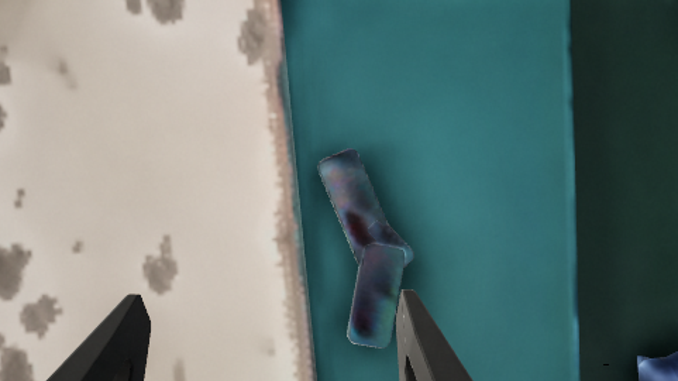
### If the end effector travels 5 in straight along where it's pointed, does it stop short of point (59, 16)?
no

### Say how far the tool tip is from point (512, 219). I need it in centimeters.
10.3 cm

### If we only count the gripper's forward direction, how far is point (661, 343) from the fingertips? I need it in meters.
0.034 m

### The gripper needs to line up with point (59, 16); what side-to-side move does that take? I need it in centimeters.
left by 7.6 cm

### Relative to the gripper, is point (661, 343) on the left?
no

